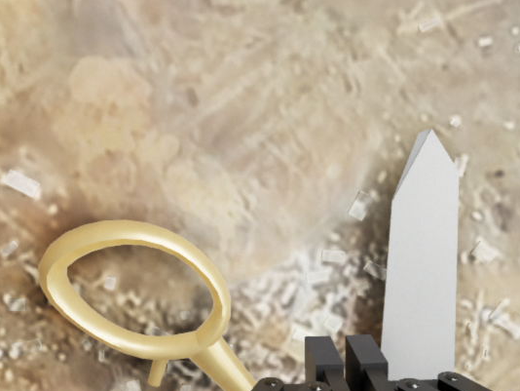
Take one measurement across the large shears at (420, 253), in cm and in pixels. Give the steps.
Physical size ≈ 1.9 cm
Edge pixels: (387, 253), (456, 255)
Size in the image = √((456 - 387)² + (255 - 253)²) = 69 px
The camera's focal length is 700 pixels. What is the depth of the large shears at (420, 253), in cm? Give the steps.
Distance = focal length × physical size / size in the image = 700 × 1.9 / 69 = 19.3 cm
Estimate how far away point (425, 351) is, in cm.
20.3
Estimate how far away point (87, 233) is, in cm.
19.5
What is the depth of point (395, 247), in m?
0.198
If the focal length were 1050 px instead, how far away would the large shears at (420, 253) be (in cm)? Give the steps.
Distance = focal length × physical size / size in the image = 1050 × 1.9 / 69 = 28.9 cm
